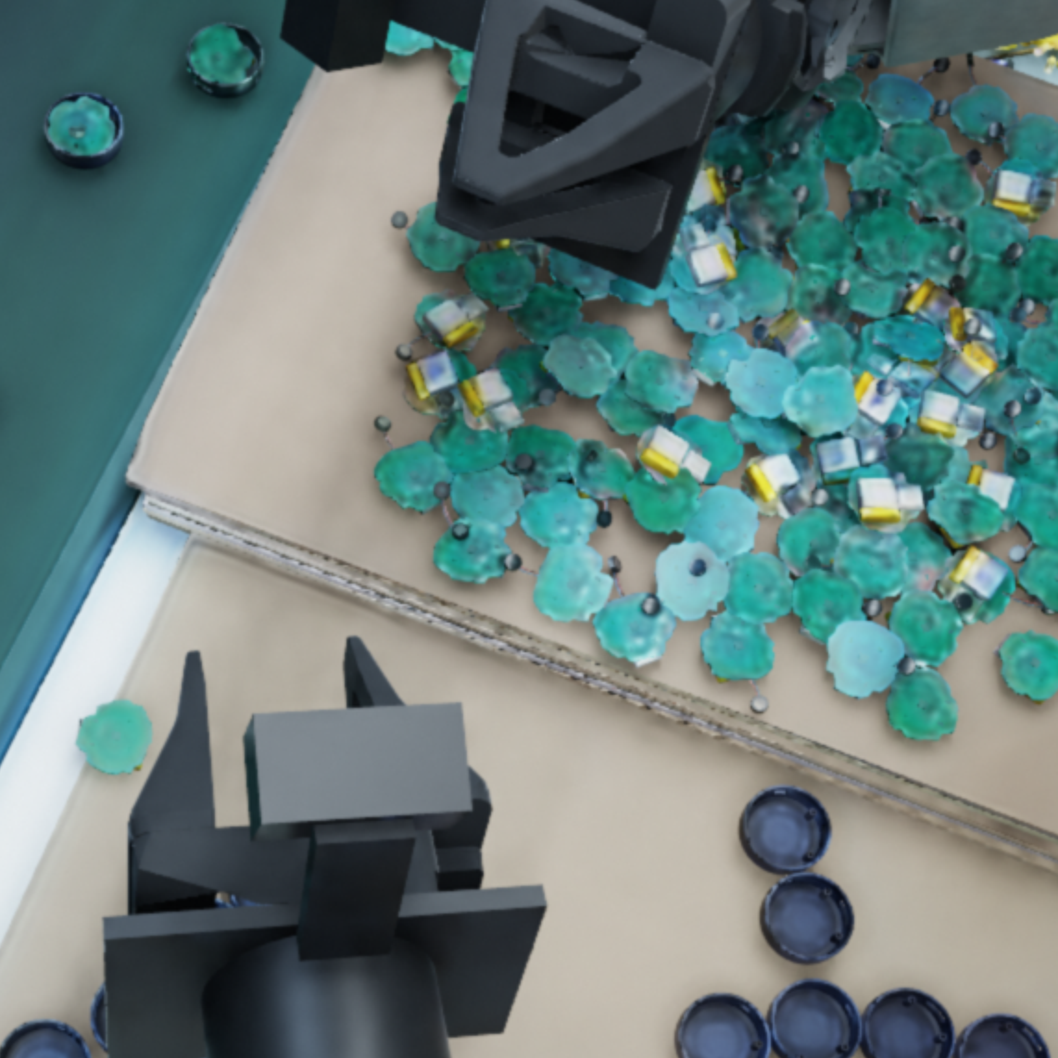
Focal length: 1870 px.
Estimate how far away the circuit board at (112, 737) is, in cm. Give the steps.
Real span: about 2.5 cm
Edge pixels: (75, 737), (151, 737)
Span in the image = 151 - 75 = 76 px
Depth = focal length * real span / span in the image = 1870 * 2.5 / 76 = 61.5 cm
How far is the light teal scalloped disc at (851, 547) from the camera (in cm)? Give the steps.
Real span: about 5.8 cm
Edge pixels: (781, 523), (942, 578)
Span in the image = sqrt((942 - 781)^2 + (578 - 523)^2) = 170 px
Depth = focal length * real span / span in the image = 1870 * 5.8 / 170 = 63.8 cm
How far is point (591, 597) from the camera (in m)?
0.625
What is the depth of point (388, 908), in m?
0.395
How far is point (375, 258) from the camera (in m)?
0.672
